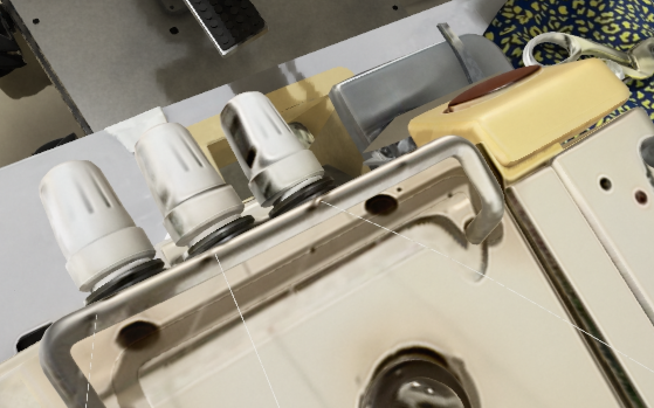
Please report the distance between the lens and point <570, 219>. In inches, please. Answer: Approximately 6.5 inches
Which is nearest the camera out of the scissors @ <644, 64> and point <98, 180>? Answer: Point <98, 180>
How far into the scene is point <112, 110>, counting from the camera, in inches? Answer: Approximately 30.6 inches
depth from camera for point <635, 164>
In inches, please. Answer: Approximately 7.0 inches
